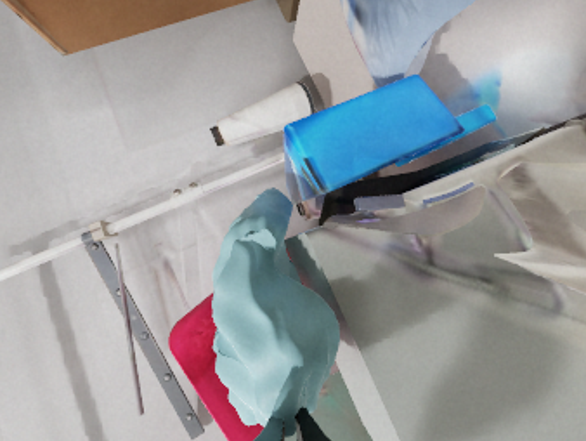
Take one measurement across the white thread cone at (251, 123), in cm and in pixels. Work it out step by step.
Real size: about 17.8 cm
Opposite edges: (215, 141), (307, 97)
Size in pixels = sqrt((307 - 215)^2 + (141 - 97)^2) = 102 px
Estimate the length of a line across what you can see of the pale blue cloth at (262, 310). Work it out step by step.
Real size: about 11.6 cm
Opposite edges: (229, 226), (301, 407)
Size in pixels = sqrt((301 - 229)^2 + (407 - 226)^2) = 195 px
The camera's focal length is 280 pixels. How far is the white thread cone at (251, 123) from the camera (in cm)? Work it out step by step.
Depth = focal length * real size / size in pixels = 280 * 17.8 / 102 = 48.9 cm
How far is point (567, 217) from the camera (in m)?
0.196
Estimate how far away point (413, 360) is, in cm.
17.1
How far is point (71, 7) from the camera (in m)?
0.278
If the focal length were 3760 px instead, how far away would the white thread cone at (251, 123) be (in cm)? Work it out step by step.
Depth = focal length * real size / size in pixels = 3760 * 17.8 / 102 = 656.2 cm
